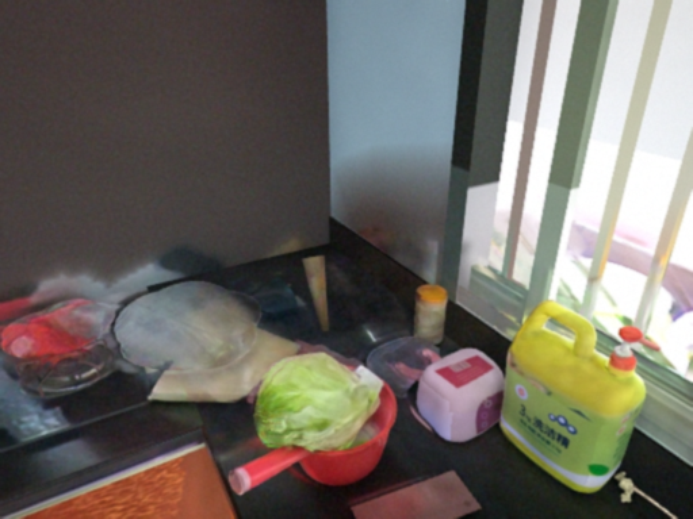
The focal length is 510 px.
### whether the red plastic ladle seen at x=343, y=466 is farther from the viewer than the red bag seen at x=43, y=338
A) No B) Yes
A) No

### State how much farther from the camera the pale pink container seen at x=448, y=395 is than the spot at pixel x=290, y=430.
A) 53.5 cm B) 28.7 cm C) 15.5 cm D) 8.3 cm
C) 15.5 cm

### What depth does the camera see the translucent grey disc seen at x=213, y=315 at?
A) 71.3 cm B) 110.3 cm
B) 110.3 cm

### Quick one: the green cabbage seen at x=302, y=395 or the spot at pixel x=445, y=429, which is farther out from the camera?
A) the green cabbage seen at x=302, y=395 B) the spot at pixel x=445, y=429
B) the spot at pixel x=445, y=429

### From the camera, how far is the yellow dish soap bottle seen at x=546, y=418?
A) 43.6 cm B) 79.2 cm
B) 79.2 cm

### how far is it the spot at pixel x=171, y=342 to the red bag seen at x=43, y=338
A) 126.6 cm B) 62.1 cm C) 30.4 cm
C) 30.4 cm

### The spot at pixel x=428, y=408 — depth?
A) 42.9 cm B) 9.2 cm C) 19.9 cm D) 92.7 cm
D) 92.7 cm

